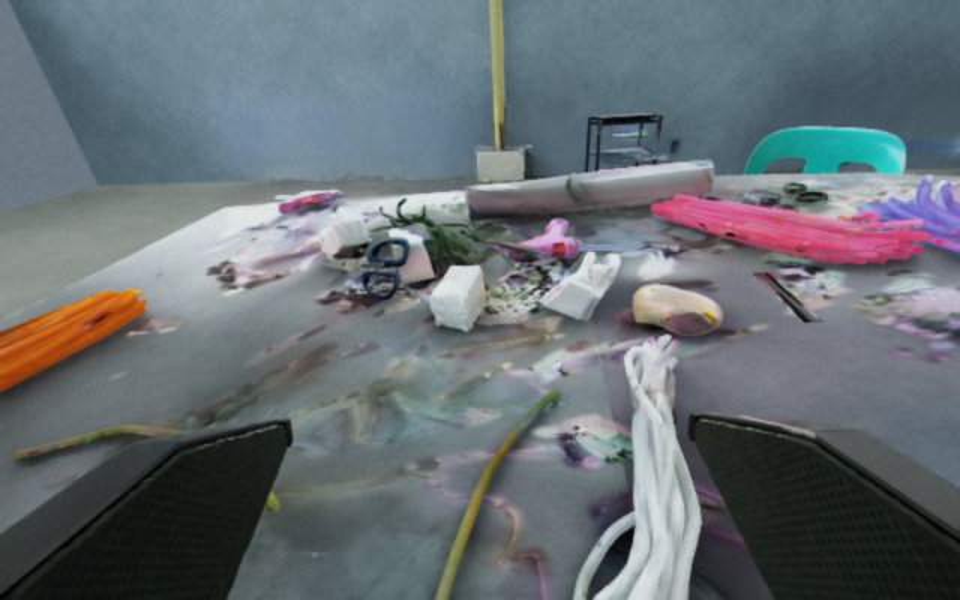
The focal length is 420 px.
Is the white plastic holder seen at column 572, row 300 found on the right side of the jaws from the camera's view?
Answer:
Yes
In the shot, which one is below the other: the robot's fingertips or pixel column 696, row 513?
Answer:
Pixel column 696, row 513
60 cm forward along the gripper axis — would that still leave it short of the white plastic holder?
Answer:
No
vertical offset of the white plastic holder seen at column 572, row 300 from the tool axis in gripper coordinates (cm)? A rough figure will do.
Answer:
Down: 5 cm
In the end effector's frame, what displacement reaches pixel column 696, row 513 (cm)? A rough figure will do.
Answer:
Right: 11 cm, then down: 11 cm, then forward: 11 cm
